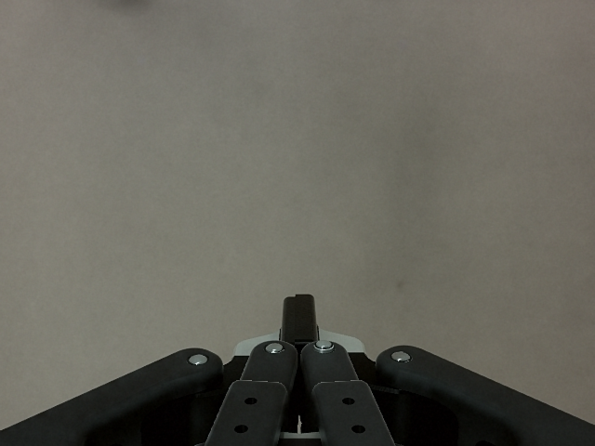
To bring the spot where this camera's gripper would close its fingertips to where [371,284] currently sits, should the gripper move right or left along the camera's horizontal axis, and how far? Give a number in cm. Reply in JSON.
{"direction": "right", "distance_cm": 4.3}

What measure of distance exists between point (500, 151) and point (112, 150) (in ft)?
0.773

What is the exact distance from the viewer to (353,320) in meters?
0.312

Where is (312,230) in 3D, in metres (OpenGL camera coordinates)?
(0.009, -0.005, -0.320)

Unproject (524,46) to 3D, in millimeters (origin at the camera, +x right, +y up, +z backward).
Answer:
(142, 110, -336)

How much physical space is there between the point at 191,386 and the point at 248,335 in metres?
0.190

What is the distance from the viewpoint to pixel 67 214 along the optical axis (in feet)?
1.053

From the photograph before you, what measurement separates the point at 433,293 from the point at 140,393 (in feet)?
0.751

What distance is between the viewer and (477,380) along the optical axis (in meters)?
0.119

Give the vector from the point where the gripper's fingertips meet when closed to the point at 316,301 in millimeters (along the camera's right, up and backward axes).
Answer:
(11, -12, -132)

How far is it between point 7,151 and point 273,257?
6.85 inches

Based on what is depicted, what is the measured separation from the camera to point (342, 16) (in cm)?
33.9

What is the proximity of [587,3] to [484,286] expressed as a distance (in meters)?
0.193

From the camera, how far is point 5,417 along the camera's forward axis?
0.998 ft

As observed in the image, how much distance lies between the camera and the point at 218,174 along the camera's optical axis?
32.4cm

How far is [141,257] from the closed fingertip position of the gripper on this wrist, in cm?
16.4

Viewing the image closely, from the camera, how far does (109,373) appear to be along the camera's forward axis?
308 millimetres

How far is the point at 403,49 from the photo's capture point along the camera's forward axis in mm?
336

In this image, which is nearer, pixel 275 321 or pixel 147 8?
pixel 275 321

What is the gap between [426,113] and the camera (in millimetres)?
330

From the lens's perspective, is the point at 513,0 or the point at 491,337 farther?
the point at 513,0

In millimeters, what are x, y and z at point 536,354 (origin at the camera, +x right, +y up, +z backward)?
(137, -76, -309)

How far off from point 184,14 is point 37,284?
18.8 cm

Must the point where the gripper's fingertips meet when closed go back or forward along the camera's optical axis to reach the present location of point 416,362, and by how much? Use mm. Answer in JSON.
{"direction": "back", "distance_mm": 55}

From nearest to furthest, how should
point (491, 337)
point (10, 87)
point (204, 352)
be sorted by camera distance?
point (204, 352) < point (491, 337) < point (10, 87)

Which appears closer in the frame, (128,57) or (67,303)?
(67,303)

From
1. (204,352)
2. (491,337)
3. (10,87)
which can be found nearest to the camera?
(204,352)
